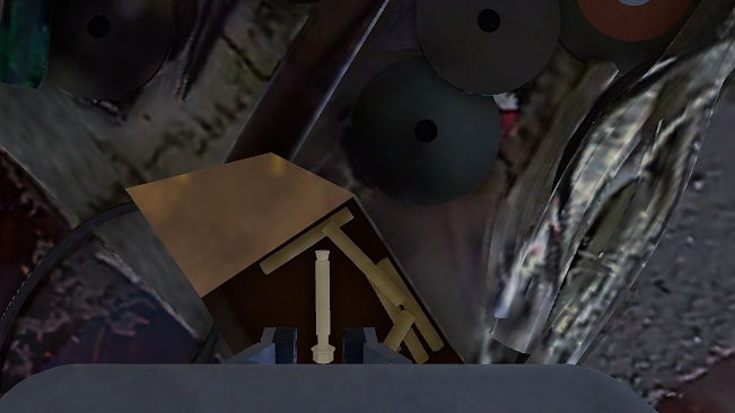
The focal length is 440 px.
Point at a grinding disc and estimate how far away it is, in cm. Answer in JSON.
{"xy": [467, 29], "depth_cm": 25.9}
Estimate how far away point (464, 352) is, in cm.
27.4
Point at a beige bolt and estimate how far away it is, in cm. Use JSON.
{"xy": [322, 301], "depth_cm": 25.3}
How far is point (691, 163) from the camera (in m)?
0.248
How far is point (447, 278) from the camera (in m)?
0.272
